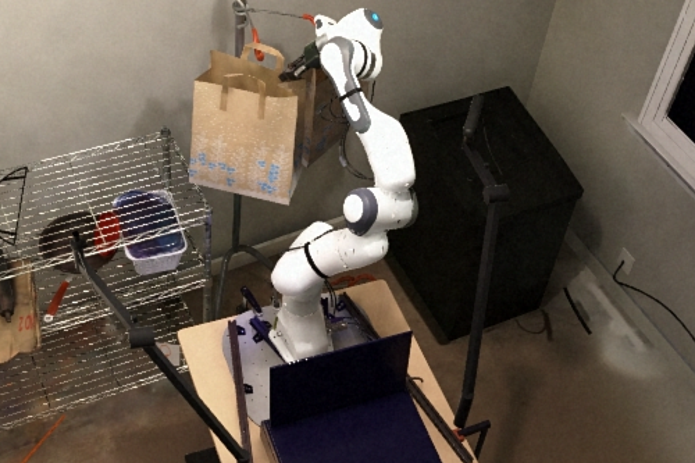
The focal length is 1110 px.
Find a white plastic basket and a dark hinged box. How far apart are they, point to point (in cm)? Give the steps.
White plastic basket: pixel (160, 264), depth: about 352.8 cm
Dark hinged box: pixel (367, 447), depth: about 298.7 cm
Offset in the image plane: about 80.7 cm
Depth offset = 352.8 - 298.7 = 54.1 cm
Distance = sqrt(offset in the image plane^2 + depth offset^2) = sqrt(80.7^2 + 54.1^2) = 97.2 cm
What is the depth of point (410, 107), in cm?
430.6
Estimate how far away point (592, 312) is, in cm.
447.2
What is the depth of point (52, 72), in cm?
334.9
